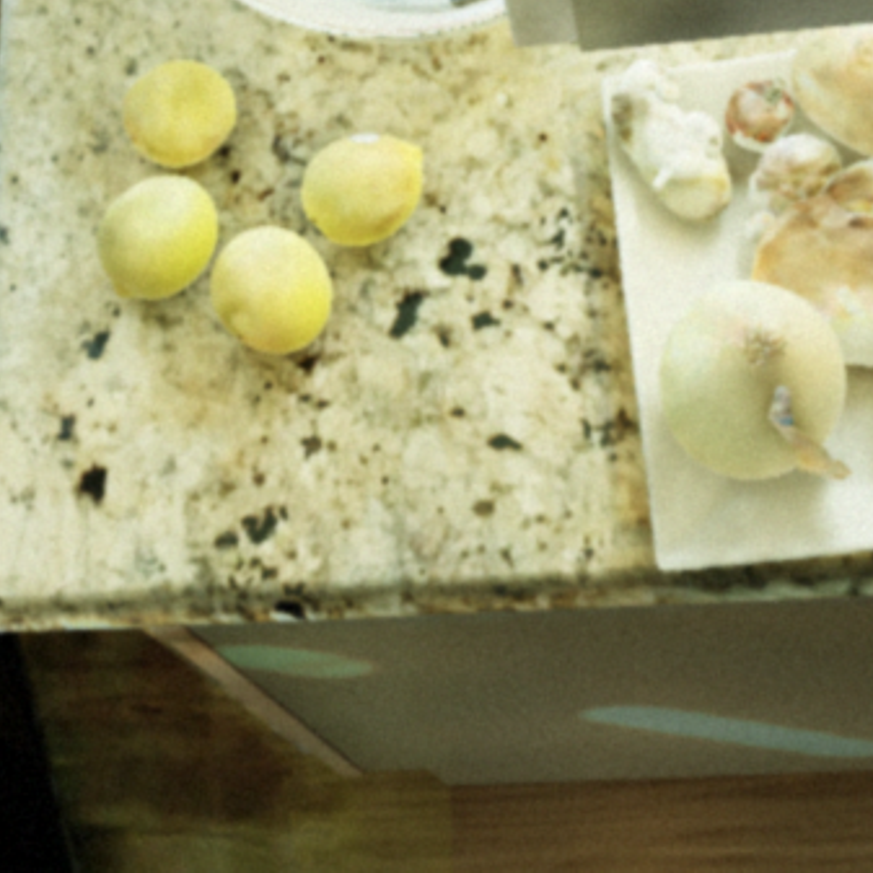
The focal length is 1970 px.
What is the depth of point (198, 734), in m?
1.908
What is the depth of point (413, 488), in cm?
100.9
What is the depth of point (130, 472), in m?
1.042
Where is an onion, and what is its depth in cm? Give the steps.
Position in the image: (770, 366)
Opposite edges: (744, 280), (758, 479)
Size in the image = sqrt((758 - 744)^2 + (479 - 280)^2) = 199 px
Real size ≈ 9.4 cm
Distance = focal length * real size / size in the image = 1970 * 9.4 / 199 = 93.1 cm
